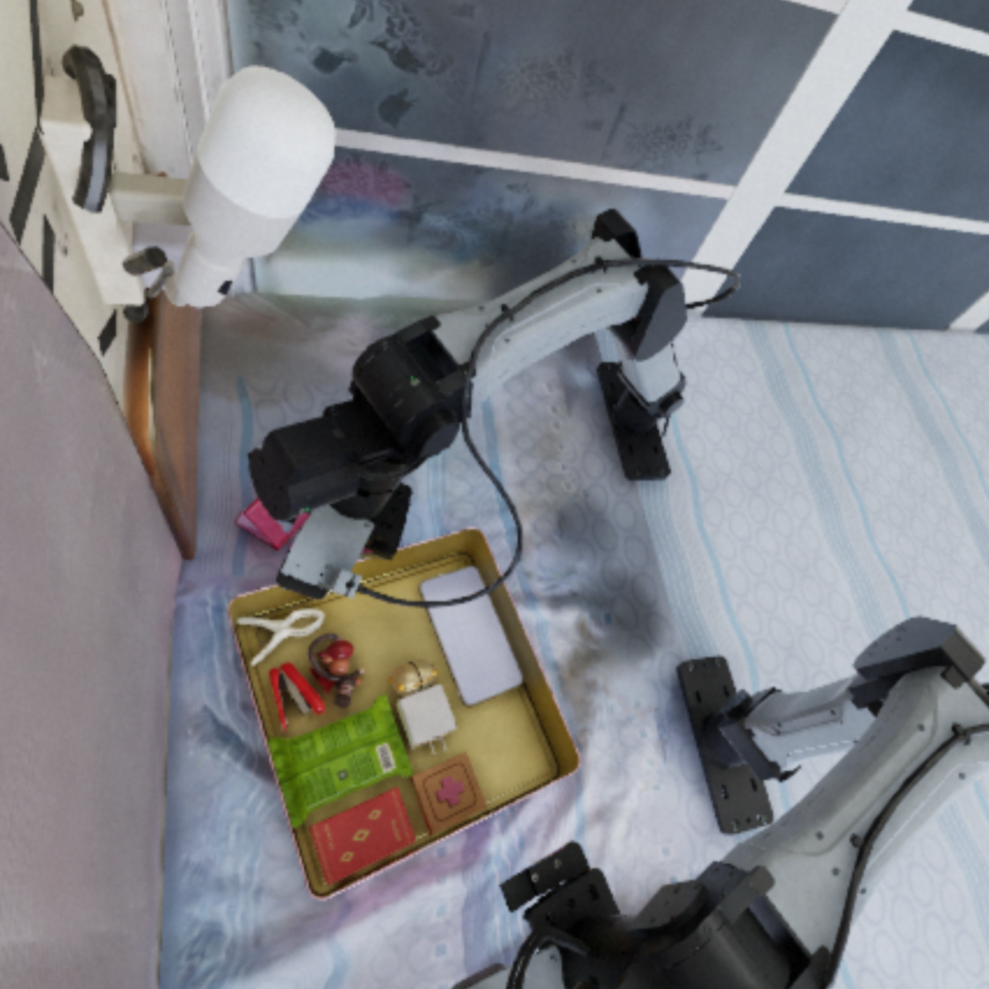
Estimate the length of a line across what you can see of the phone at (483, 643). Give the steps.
Real size ≈ 7.4 cm
Edges: (446, 659), (505, 635)
Size in pixels = √((505 - 446)² + (659 - 635)²) = 64 px
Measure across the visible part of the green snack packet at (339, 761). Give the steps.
Real size ≈ 7.1 cm
Edges: (325, 724), (351, 793)
Size in pixels = √((351 - 325)² + (793 - 724)²) = 74 px
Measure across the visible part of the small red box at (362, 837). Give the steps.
Real size ≈ 5.4 cm
Edges: (349, 808), (373, 862)
Size in pixels = √((373 - 349)² + (862 - 808)²) = 59 px
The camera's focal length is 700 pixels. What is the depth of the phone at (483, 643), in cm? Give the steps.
Depth = focal length × real size / size in pixels = 700 × 7.4 / 64 = 80.9 cm
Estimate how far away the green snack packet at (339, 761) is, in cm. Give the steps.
Depth = focal length × real size / size in pixels = 700 × 7.1 / 74 = 67.2 cm
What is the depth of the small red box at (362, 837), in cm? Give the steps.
Depth = focal length × real size / size in pixels = 700 × 5.4 / 59 = 64.1 cm
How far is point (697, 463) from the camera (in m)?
1.067
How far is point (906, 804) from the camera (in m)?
0.393
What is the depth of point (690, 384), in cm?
114.0
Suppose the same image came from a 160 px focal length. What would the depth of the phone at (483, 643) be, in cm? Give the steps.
Depth = focal length × real size / size in pixels = 160 × 7.4 / 64 = 18.5 cm
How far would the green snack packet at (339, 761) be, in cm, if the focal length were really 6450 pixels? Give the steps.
Depth = focal length × real size / size in pixels = 6450 × 7.1 / 74 = 618.9 cm
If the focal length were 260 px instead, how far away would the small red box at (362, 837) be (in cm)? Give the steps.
Depth = focal length × real size / size in pixels = 260 × 5.4 / 59 = 23.8 cm
